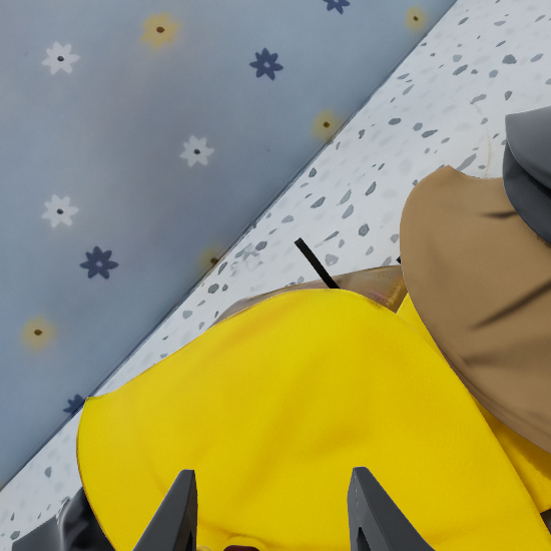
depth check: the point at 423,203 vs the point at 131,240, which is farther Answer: The point at 131,240
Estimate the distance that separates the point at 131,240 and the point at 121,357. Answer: ~14 centimetres
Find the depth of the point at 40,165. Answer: ~49 centimetres
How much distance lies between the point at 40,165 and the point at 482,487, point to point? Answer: ~49 centimetres
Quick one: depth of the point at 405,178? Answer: ~46 centimetres
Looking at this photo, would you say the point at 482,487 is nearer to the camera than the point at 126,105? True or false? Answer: True
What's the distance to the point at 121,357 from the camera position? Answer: ~57 centimetres
